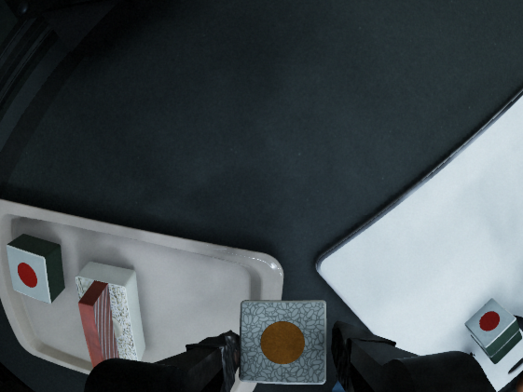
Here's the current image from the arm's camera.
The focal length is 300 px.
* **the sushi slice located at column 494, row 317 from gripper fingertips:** 198 millimeters
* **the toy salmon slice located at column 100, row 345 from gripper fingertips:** 109 millimeters
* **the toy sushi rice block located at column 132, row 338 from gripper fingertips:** 109 millimeters
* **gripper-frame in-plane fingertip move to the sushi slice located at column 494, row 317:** right 180 millimeters, down 32 millimeters
